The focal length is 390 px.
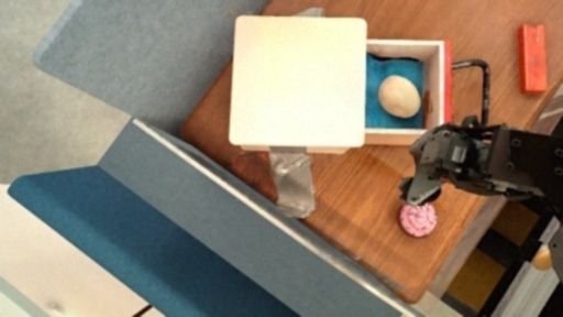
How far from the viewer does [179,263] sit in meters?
0.628

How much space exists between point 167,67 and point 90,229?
0.287 m

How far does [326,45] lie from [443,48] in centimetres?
14.0

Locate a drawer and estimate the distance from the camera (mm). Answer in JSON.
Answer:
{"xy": [441, 102], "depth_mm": 459}

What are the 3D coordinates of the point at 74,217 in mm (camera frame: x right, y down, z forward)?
(-301, 85, 573)

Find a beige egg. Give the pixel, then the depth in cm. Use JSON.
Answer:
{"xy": [405, 106], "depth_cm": 47.3}

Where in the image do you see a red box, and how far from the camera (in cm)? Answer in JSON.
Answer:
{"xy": [530, 46], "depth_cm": 53.3}

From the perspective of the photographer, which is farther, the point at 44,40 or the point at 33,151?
the point at 33,151

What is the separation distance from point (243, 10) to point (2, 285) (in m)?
0.477

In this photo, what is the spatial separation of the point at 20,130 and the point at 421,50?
128.5 cm

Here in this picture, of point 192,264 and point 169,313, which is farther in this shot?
point 192,264

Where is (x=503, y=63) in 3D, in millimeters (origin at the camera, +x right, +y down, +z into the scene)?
(308, -132, 548)

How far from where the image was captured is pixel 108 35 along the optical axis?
0.317 m

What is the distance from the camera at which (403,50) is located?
484mm

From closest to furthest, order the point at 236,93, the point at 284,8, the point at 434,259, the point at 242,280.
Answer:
1. the point at 236,93
2. the point at 434,259
3. the point at 284,8
4. the point at 242,280

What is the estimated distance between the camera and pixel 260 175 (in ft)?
1.792

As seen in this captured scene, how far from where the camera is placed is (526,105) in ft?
1.773

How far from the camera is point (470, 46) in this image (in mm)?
552

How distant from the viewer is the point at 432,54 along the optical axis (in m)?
0.489

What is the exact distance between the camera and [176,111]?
52.7cm
